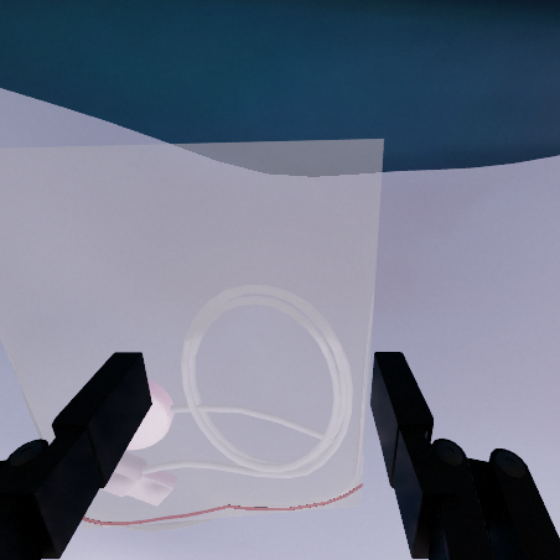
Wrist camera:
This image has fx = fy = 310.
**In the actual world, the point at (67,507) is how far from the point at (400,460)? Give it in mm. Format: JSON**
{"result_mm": 63}

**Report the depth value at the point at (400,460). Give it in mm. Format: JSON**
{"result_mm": 66}

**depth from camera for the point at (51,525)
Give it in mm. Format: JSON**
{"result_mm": 67}

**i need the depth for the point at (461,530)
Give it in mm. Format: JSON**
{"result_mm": 52}

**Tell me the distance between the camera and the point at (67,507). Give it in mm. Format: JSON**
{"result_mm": 71}

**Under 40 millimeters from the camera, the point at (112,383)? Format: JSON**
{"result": false}

